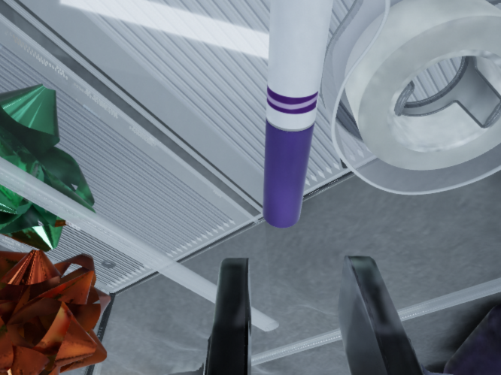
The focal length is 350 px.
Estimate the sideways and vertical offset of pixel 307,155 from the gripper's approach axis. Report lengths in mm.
right by 5 millimeters / up by 21 millimeters

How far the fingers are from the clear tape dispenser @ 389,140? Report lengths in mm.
roughly 45 millimeters

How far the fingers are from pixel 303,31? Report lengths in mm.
roughly 62 millimeters

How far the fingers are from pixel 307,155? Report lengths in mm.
roughly 40 millimeters

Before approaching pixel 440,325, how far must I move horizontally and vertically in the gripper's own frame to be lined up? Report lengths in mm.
right by 106 millimeters / down by 125 millimeters

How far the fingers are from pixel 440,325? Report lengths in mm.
roughly 186 millimeters

